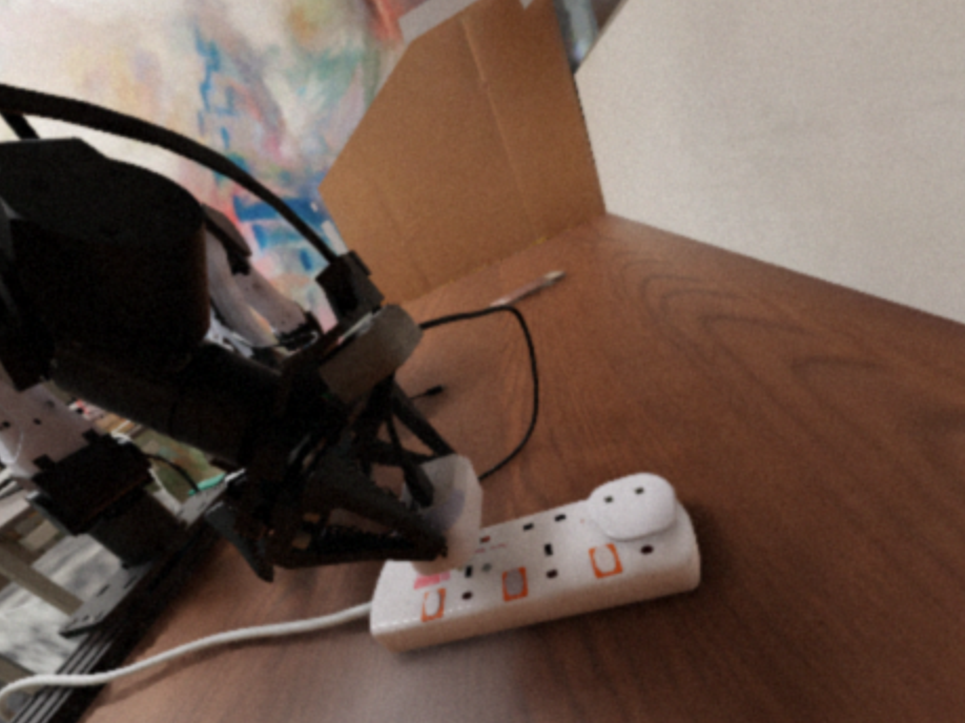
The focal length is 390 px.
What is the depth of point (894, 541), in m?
0.189
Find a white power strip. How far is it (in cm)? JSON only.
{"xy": [551, 545], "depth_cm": 24.1}
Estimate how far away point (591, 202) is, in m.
1.179
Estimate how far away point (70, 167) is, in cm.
14.5
